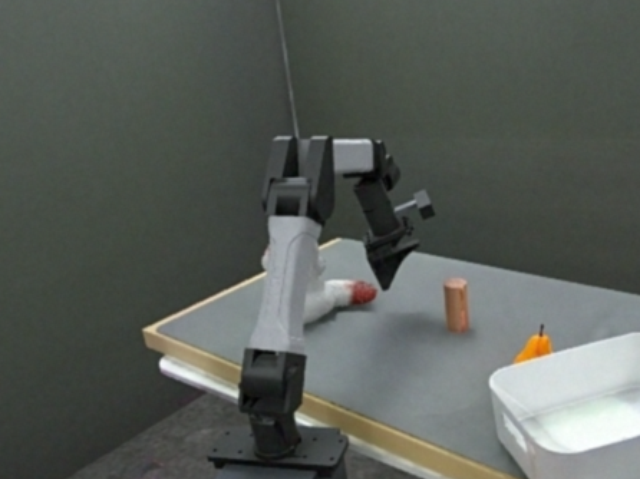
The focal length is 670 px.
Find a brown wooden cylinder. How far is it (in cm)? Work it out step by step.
Location: (457, 300)
Opposite edges: (454, 278), (458, 332)
Span in the image = sqrt((458 - 454)^2 + (332 - 278)^2) = 54 px
Real span: about 10.4 cm
Depth = focal length * real span / span in the image = 670 * 10.4 / 54 = 129.0 cm
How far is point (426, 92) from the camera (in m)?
2.289
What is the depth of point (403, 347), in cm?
123.6
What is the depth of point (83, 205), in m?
2.115
